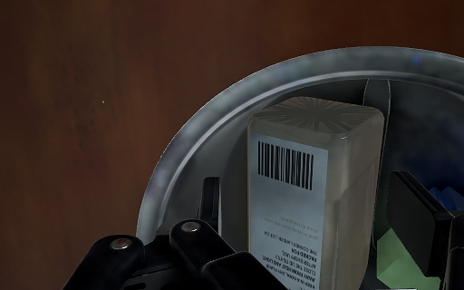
- How should I move — left/right, up/down — so the gripper aims at the spot at (38, 4)? (Unit: cm) No need to be exact. Just the number. Positive means right and down.
= (-13, -7)
- Move the jaws to point at the spot at (369, 28): how far each way? (Unit: cm) No need to be exact. Just the number. Use signs: + is right and down.
= (3, -6)
- If the gripper moves 2 cm in the direction it points, is it still short of the spot at (369, 28), or not? Yes or no?
= Yes
- How far does the camera sit from the spot at (450, 125)? (Unit: cm) No need to be exact. Just the number.
= 18
- Shift the hand to face the spot at (450, 125): how much over and up or down? (Unit: cm) No need to be exact. Just the number. Count right and down as positive.
= (7, -2)
- In the direction the gripper is pointing, how far off is the spot at (38, 4)? (Unit: cm) No need to be exact. Just the number.
= 9
